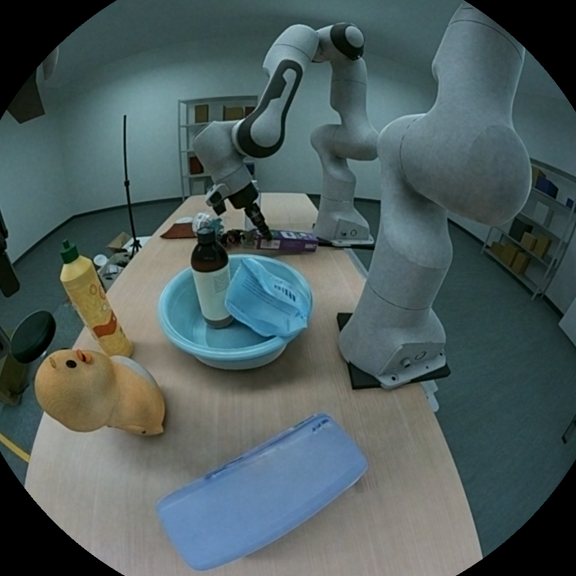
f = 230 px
[INFO] range to the dark bottle at (x=218, y=272): 36 cm.
[INFO] the stool at (x=36, y=334) behind the yellow cleaner bottle at (x=82, y=275) (depth): 36 cm.
[INFO] the surface at (x=252, y=322) vs the purple box at (x=278, y=241) farther: The purple box at (x=278, y=241).
